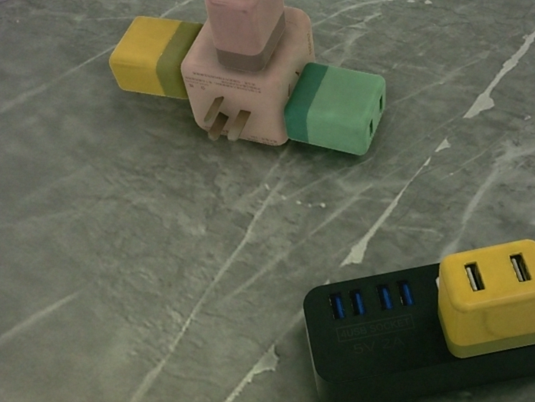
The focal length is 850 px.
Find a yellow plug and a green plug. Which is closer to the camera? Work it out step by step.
Yellow plug: at (520, 282), depth ≈ 32.6 cm
Green plug: at (343, 126), depth ≈ 44.2 cm
Comparison: 32.6 < 44.2
Closer to the camera: yellow plug
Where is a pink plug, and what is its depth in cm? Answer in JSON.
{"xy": [252, 29], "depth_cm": 41.1}
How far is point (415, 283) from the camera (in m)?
0.382
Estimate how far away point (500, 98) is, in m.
0.482
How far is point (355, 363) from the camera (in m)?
0.363
